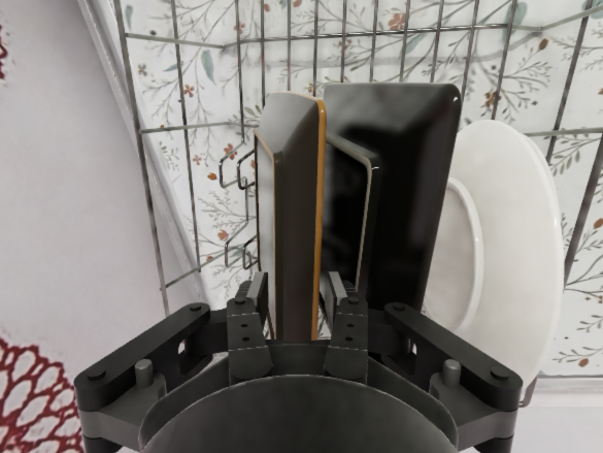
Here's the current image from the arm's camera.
Question: From this vantage point, how far off is point (66, 69)?
Answer: About 40.4 centimeters.

Question: depth from camera for point (201, 277)
Answer: About 47.8 centimeters.

Question: Estimate the camera's range to point (31, 401).
Answer: About 31.5 centimeters.

Question: Estimate the distance from the camera to point (429, 259).
Answer: About 15.7 centimeters.

Question: the depth at point (298, 328)?
Answer: About 20.6 centimeters.

Question: Determine whether point (535, 298) is positioned at a distance of less than 43 centimeters from the camera. (yes/no)
Answer: Yes.

